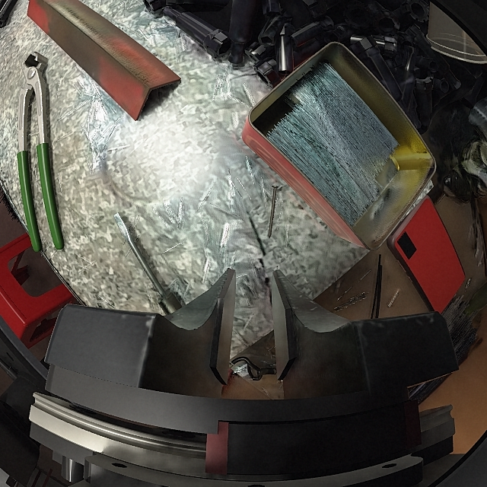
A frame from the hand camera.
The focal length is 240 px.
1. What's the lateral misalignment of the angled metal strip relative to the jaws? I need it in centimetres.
15.6 cm left
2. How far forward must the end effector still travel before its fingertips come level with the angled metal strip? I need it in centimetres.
13.8 cm
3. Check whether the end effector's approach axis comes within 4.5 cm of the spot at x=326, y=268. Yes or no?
no
